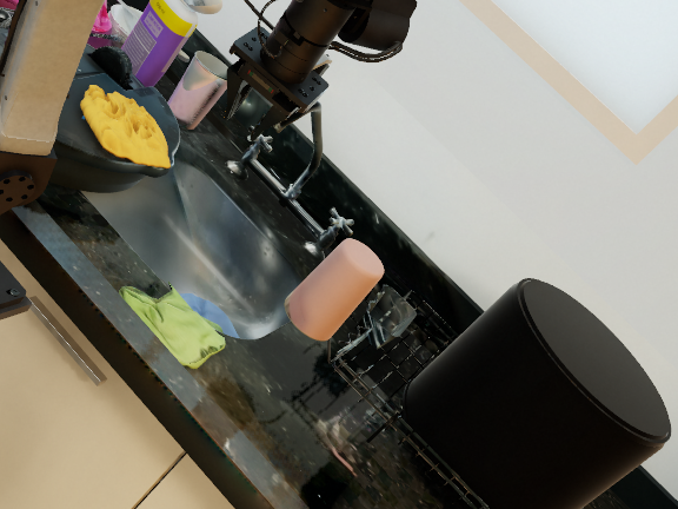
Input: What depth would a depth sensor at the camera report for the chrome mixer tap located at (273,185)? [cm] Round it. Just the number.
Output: 138
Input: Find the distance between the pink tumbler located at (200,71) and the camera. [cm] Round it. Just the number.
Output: 134
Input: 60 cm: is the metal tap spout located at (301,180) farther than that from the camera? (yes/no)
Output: Yes
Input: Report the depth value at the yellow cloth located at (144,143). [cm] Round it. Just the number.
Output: 108
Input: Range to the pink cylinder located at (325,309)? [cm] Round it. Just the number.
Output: 98
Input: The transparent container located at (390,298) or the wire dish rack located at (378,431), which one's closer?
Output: wire dish rack
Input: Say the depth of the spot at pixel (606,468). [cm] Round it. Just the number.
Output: 101
